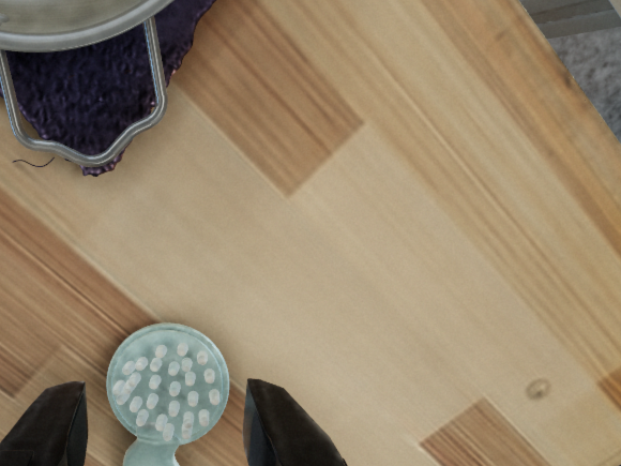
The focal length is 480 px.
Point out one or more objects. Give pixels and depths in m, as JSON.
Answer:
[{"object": "light blue brush", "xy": [187, 382], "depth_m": 0.144}]

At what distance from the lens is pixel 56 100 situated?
124 mm

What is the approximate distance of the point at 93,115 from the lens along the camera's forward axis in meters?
0.13

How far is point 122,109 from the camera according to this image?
13.0 cm

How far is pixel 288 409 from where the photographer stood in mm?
134

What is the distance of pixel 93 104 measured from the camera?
0.13 metres

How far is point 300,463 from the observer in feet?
0.37

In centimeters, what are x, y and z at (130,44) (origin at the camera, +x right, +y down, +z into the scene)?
(-5.0, -5.1, 12.7)

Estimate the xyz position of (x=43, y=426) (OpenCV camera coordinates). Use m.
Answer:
(-0.070, 0.051, 0.107)

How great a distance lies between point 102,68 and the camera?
0.13 metres

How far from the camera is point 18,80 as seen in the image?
0.12m
